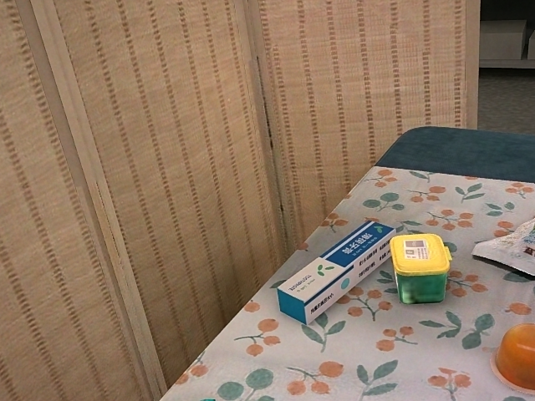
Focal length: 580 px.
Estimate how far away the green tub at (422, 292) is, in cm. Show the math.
True span ≈ 6.4 cm
Opposite edges: (397, 287), (445, 288)
Span in pixels = √((445 - 397)² + (288 - 287)²) = 48 px
Distance from the camera = focal length × true span / span in pixels = 580 × 6.4 / 48 = 77.3 cm
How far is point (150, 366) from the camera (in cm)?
130.3
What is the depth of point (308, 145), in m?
1.446
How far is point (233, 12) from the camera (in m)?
1.270
